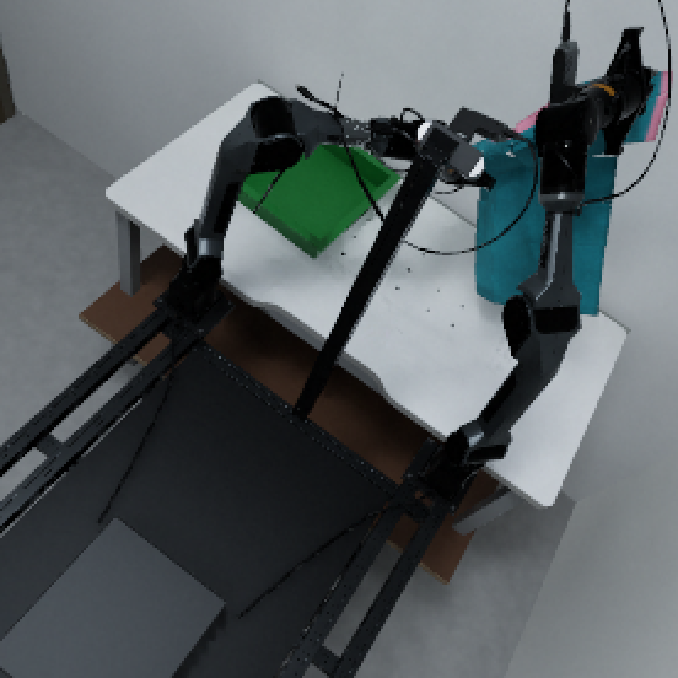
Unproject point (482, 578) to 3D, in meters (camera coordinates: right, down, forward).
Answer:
(0.462, 0.803, 1.910)

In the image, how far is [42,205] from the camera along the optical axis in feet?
7.312

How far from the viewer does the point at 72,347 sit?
195.2 centimetres

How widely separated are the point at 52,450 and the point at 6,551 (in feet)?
0.609

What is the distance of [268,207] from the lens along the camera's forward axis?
55.57 inches

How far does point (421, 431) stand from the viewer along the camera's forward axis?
1695 millimetres

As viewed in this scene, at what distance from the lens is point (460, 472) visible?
107.6 cm

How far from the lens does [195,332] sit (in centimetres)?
119.8

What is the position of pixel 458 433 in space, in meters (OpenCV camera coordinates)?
(0.201, 0.176, 1.037)

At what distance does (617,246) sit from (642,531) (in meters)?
0.787

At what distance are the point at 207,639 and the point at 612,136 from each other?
100.1cm

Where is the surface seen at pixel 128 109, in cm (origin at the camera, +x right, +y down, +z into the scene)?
(-71.7, -74.2, 210.5)

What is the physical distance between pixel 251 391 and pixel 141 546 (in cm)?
39.1

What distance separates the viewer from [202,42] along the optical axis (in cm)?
177.3

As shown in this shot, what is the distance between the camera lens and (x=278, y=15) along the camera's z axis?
1.599 metres

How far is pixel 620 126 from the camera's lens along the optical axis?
941 millimetres

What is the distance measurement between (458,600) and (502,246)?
3.817ft

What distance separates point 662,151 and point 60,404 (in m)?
1.295
